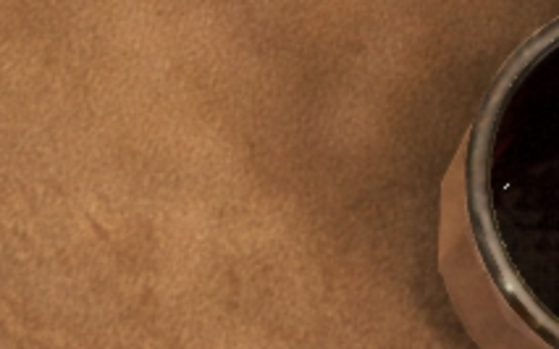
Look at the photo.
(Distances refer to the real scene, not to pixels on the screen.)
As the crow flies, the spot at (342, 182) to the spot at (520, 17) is 0.062 m.
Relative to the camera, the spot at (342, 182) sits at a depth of 0.372 m.
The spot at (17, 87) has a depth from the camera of 0.375 m.
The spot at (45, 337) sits 0.362 m from the camera.
